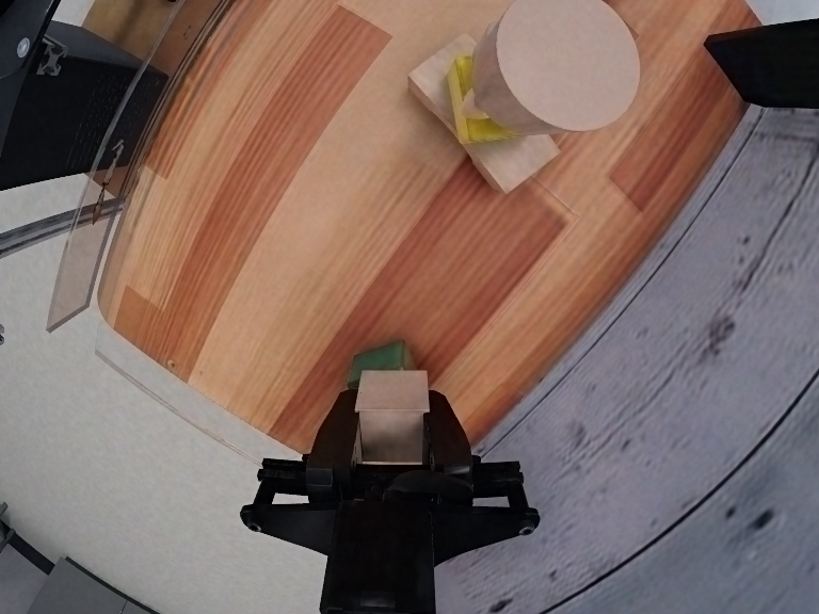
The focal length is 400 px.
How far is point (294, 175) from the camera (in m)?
0.17
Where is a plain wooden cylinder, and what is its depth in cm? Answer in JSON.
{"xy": [573, 85], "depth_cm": 5.9}
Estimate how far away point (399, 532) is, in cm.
10.0
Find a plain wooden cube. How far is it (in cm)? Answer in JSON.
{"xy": [399, 433], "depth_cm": 15.6}
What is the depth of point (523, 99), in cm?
6.1
